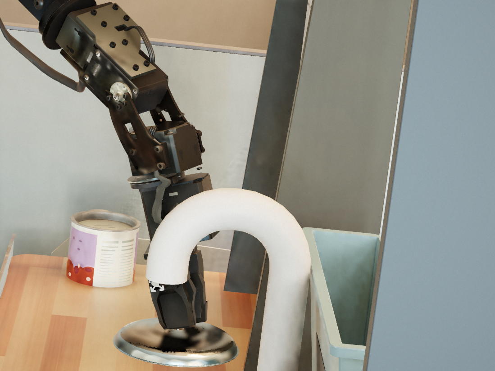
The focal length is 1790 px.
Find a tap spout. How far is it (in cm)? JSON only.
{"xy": [173, 265], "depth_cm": 112.8}
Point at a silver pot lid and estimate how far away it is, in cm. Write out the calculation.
Location: (172, 353)
Edges: (114, 336), (239, 349)
Size in pixels = sqrt((239 - 114)^2 + (349 - 336)^2) = 126 px
True size: about 9.0 cm
Distance from the camera = focal length * true size / size in pixels = 1790 * 9.0 / 126 = 127.9 cm
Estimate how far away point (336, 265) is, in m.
1.25
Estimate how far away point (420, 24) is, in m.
0.61
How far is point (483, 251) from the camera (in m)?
0.63
